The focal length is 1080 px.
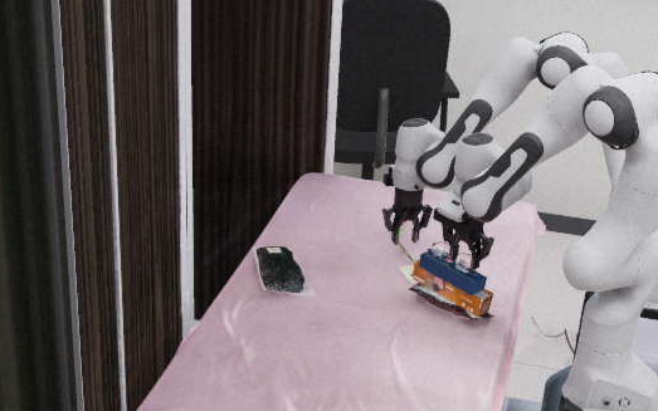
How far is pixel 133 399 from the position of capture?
2699mm

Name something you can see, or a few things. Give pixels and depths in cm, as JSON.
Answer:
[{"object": "brown snack bag", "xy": [433, 301], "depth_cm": 262.4}, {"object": "brown cookie box", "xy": [474, 303], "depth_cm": 254.7}]

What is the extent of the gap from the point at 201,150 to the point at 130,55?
40.95 inches

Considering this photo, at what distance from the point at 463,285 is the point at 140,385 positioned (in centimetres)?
86.2

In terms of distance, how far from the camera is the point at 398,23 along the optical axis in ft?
12.946

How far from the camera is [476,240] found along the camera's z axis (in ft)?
8.140

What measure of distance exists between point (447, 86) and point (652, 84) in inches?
92.17

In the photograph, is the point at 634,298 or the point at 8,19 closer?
the point at 8,19

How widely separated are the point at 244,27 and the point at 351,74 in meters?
0.878

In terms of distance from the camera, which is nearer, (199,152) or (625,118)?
(625,118)

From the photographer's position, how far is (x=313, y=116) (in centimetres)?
336.8

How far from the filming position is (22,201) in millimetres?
1641

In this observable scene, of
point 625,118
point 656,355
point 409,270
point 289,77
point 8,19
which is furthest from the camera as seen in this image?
point 289,77

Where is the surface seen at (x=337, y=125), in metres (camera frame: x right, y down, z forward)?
(0.034, -0.311, 4.167)

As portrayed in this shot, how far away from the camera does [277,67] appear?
3.297 meters

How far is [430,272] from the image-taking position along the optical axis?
8.549ft

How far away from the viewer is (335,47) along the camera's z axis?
10.736ft

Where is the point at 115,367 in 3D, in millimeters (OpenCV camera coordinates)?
(-488, 370, 2467)
